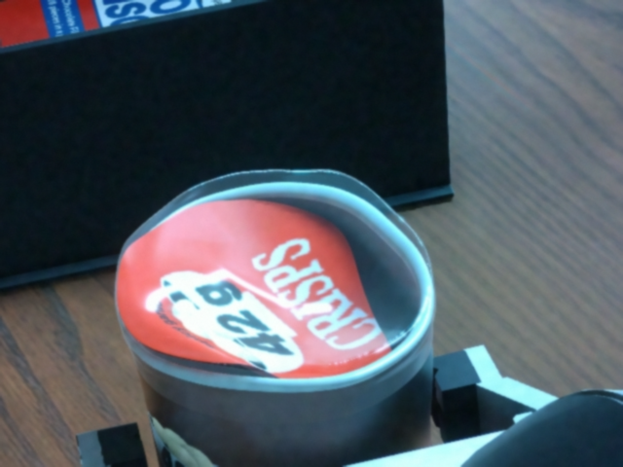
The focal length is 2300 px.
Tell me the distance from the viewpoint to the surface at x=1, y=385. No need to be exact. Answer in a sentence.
It's roughly 25 inches from the lens.
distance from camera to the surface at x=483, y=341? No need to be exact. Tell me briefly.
Roughly 25 inches from the viewpoint.
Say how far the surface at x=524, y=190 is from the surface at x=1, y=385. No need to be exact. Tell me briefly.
About 6 inches, straight-line.
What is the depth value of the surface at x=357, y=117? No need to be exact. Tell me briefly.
26 inches or so.
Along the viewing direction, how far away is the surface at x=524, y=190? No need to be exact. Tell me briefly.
Estimated at 27 inches.
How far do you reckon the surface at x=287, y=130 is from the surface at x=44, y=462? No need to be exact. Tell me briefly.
~5 inches
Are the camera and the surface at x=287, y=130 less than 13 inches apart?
No
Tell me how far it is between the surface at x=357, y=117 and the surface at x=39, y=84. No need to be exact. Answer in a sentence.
The distance is about 4 inches.
